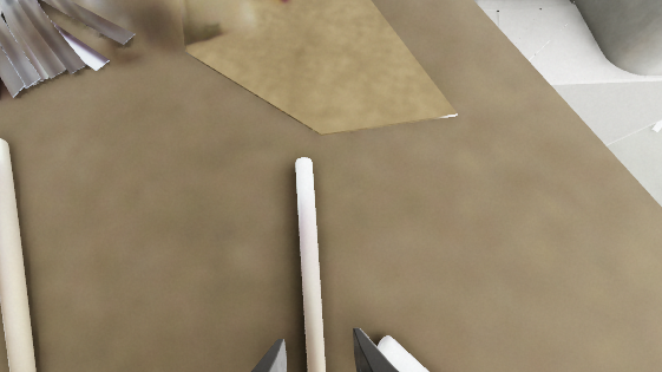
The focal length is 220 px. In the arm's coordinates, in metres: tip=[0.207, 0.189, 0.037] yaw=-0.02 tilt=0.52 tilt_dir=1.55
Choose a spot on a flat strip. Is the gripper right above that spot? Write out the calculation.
Flat strip: pixel (12, 77)
Spot straight below the gripper: (320, 331)
Error right in the picture ≈ -0.255 m
Error up in the picture ≈ 0.212 m
Picture right, in the arm's axes = (cos(yaw), sin(yaw)) = (cos(-0.02), sin(-0.02)) = (1.000, -0.020)
Picture up, in the arm's axes = (-sin(yaw), cos(yaw)) = (0.020, 1.000)
Move = error right × picture right + error up × picture up = -0.255 × (1.000, -0.020) + 0.212 × (0.020, 1.000) = (-0.251, 0.217) m
Goal = tip + move = (0.207, 0.189) + (-0.251, 0.217) = (-0.044, 0.406) m
Distance to move = √((-0.251)² + 0.217²) = 0.332 m
Lined up (within 0.02 m)? 0.332 ≥ 0.02, so no
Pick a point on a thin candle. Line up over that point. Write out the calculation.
Thin candle: pixel (12, 281)
Spot straight below the gripper: (320, 331)
Error right in the picture ≈ -0.188 m
Error up in the picture ≈ 0.038 m
Picture right, in the arm's axes = (cos(yaw), sin(yaw)) = (cos(-0.02), sin(-0.02)) = (1.000, -0.020)
Picture up, in the arm's axes = (-sin(yaw), cos(yaw)) = (0.020, 1.000)
Move = error right × picture right + error up × picture up = -0.188 × (1.000, -0.020) + 0.038 × (0.020, 1.000) = (-0.187, 0.042) m
Goal = tip + move = (0.207, 0.189) + (-0.187, 0.042) = (0.020, 0.231) m
Distance to move = √((-0.187)² + 0.042²) = 0.192 m
Already lined up (within 0.02 m)? 0.192 ≥ 0.02, so no
